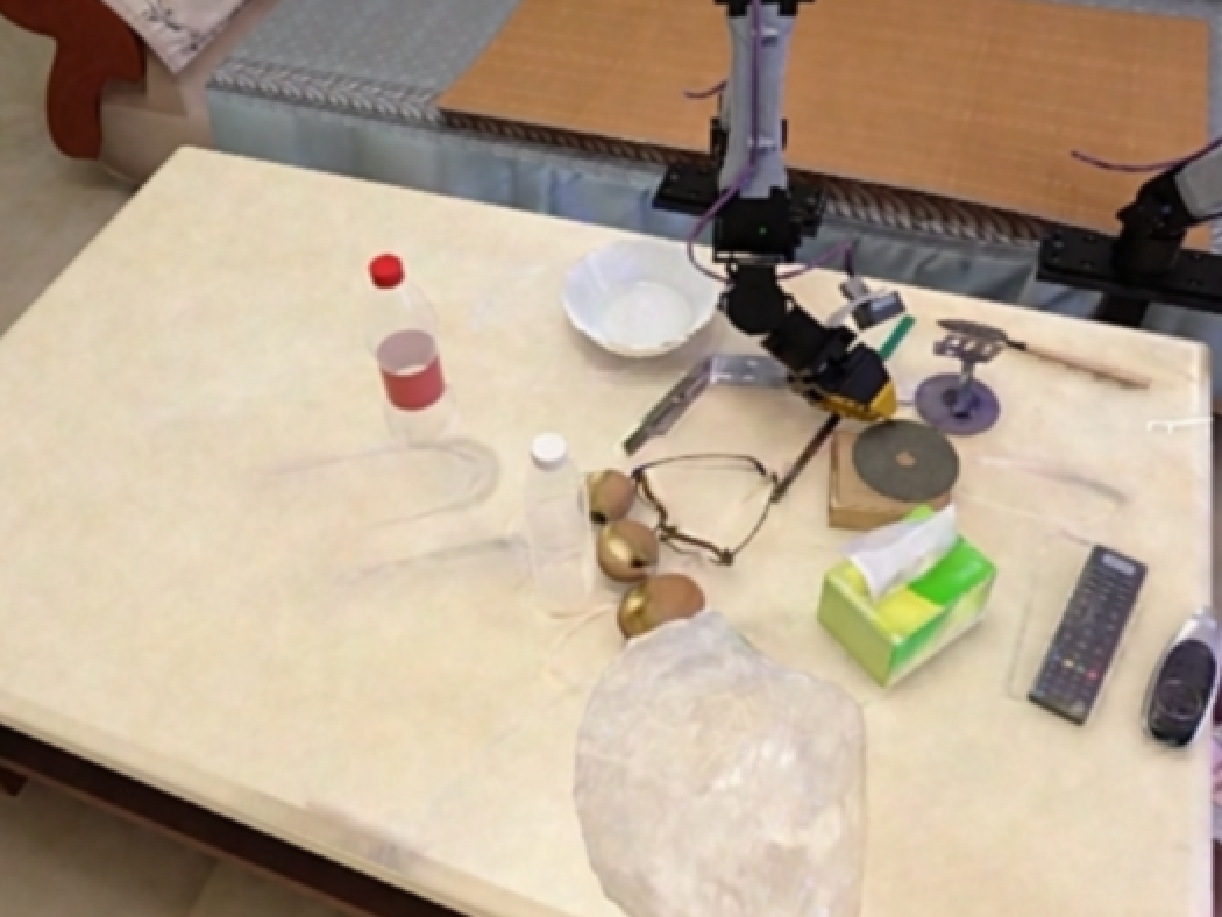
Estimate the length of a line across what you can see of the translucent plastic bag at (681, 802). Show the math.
Actual span ≈ 23.5 cm
Edge pixels: (575, 802), (868, 802)
Apparent span = 868 - 575 = 293 px
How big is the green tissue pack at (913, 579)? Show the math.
Actual span ≈ 14.5 cm
Edge pixels: (833, 639), (968, 540)
Apparent span = √((968 - 833)² + (639 - 540)²) = 167 px
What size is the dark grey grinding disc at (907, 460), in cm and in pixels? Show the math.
Actual span ≈ 10.0 cm
Edge pixels: (851, 460), (958, 460)
Apparent span = 958 - 851 = 107 px
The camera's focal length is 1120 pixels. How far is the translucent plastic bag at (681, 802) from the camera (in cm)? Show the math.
Depth = focal length · actual span / apparent span = 1120 · 23.5 / 293 = 89.8 cm
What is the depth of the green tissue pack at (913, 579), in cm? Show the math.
Depth = focal length · actual span / apparent span = 1120 · 14.5 / 167 = 97.2 cm
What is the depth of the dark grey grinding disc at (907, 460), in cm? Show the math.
Depth = focal length · actual span / apparent span = 1120 · 10.0 / 107 = 104.7 cm
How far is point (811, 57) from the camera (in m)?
1.72
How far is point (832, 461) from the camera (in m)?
1.10
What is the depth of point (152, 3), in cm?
188.9
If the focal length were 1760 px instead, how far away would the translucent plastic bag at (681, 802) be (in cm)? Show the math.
Depth = focal length · actual span / apparent span = 1760 · 23.5 / 293 = 141.2 cm
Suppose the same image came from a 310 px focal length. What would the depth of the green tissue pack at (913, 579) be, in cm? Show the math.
Depth = focal length · actual span / apparent span = 310 · 14.5 / 167 = 26.9 cm
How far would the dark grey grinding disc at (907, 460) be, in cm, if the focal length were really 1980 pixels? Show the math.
Depth = focal length · actual span / apparent span = 1980 · 10.0 / 107 = 185.0 cm
